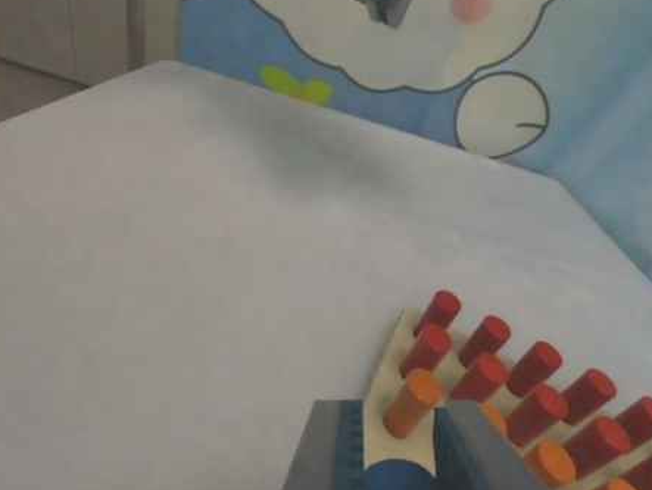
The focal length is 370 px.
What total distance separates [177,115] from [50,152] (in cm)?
11.4

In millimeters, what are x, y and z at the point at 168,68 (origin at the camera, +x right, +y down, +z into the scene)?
(-177, -205, 429)

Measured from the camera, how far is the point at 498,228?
0.349 meters

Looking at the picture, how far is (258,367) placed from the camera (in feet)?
0.602

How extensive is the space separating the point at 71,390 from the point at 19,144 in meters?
0.190

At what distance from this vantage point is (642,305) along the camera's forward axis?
1.027 feet

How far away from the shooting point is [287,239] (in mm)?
258

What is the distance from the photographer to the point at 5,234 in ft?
0.672

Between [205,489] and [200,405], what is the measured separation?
3.0 centimetres

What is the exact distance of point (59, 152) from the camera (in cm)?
26.5

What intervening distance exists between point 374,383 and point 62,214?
0.642 ft

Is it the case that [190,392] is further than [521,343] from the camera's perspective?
No

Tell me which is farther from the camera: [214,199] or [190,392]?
[214,199]

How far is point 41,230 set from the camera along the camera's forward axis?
21.2 cm

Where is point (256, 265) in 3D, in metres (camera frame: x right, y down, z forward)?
(-0.040, 0.011, 0.232)

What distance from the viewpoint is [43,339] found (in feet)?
0.560

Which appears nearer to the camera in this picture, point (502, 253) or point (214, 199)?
point (214, 199)
